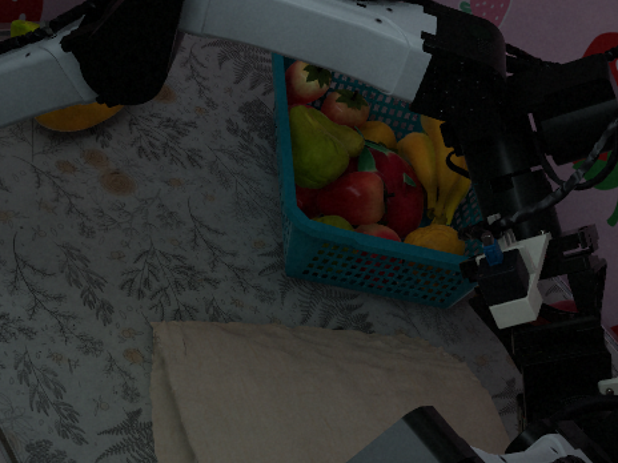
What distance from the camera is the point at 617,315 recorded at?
1.327 meters

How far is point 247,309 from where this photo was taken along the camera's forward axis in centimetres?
111.7

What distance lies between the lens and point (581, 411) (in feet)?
2.283

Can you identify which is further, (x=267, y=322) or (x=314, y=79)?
(x=314, y=79)

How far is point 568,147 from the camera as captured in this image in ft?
2.718

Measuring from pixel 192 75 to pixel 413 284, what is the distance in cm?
40.6

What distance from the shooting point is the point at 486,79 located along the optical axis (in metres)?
0.795

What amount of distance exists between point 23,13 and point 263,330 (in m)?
0.550

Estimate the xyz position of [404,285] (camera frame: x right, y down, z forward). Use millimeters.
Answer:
(105, 60, 1225)

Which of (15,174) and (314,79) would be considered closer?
(15,174)

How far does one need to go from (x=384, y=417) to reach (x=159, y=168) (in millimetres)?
396

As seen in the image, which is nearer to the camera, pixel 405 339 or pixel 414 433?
pixel 414 433

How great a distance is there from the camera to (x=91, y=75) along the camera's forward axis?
0.819m

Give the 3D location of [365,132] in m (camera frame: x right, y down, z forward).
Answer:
(0.069, -0.120, 1.344)

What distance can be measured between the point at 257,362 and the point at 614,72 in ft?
1.852

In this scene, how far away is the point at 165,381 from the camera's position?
3.305 feet

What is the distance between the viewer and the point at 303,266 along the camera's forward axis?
3.771ft
